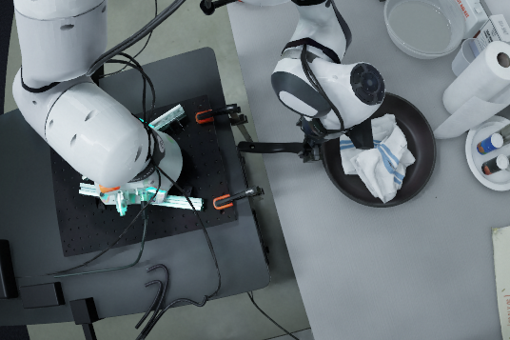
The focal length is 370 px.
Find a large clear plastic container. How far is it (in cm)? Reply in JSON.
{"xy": [412, 29], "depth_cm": 109.9}
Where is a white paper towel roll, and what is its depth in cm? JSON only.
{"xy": [466, 97], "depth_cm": 91.8}
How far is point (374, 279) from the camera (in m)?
0.885
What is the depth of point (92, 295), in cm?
70.9
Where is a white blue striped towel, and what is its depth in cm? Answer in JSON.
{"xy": [376, 164], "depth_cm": 89.2}
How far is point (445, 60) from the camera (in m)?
1.090
